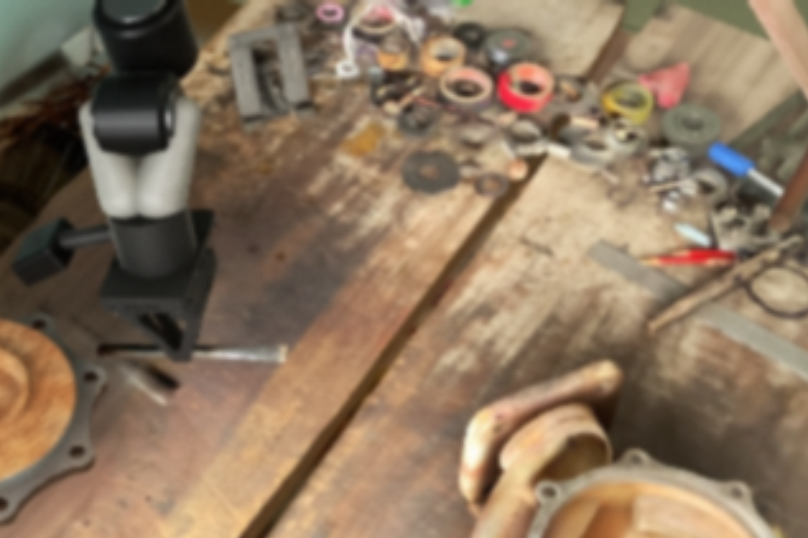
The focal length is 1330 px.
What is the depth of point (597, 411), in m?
0.957
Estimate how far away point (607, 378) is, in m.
0.924
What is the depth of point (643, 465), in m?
0.894
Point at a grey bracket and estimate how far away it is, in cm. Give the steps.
Position in the image: (276, 82)
Endpoints: (260, 28), (278, 119)
Apparent span = sqrt((278 - 260)^2 + (119 - 28)^2) = 93 px
Actual span: about 8.6 cm
Depth = focal length * actual span / apparent span = 1330 * 8.6 / 93 = 123.0 cm
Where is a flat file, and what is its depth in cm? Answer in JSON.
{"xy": [258, 353], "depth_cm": 101.1}
